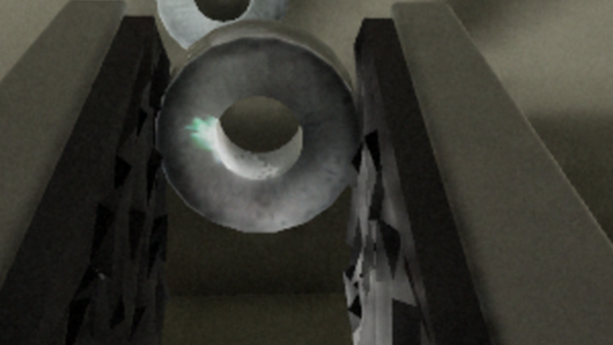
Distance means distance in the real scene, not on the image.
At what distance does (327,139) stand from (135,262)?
0.019 m

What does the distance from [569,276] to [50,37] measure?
0.041 metres

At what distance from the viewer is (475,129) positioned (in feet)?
0.213

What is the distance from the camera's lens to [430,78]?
7.3 cm

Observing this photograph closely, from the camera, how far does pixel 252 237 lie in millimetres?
133

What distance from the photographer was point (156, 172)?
0.266ft

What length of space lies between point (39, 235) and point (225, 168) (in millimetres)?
33

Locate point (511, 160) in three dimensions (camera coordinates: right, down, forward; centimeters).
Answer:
(1.0, -0.1, 6.1)

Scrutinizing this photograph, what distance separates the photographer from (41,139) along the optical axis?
6.3 cm

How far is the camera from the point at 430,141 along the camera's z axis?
0.065 metres

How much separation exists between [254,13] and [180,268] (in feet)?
0.087

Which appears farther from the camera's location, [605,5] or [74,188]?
[605,5]

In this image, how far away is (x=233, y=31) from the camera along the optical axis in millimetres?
87

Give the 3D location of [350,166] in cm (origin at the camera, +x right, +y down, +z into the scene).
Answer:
(0.3, 0.0, 8.7)

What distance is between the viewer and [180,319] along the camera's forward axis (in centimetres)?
12.5
